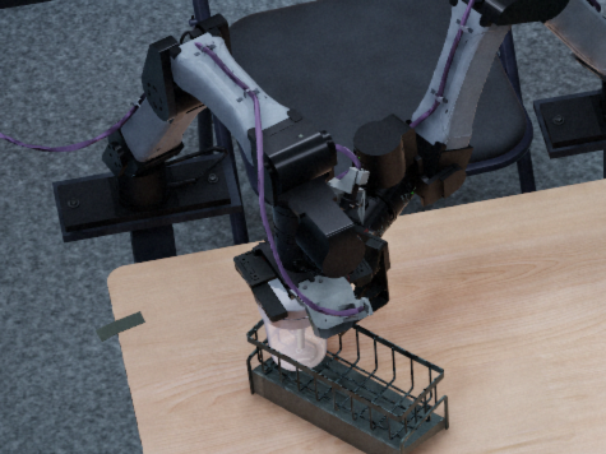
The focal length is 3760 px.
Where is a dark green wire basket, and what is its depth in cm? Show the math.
Position in the image: (393, 429)
Opposite edges: (321, 428), (373, 332)
Size in the image = √((373 − 321)² + (428 − 332)²) = 109 px
Real size ≈ 13.2 cm
Distance from the camera = focal length × real size / size in the image = 3760 × 13.2 / 109 = 455.3 cm
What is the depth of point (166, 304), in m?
4.610
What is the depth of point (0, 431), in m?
5.278
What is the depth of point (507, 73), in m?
5.155
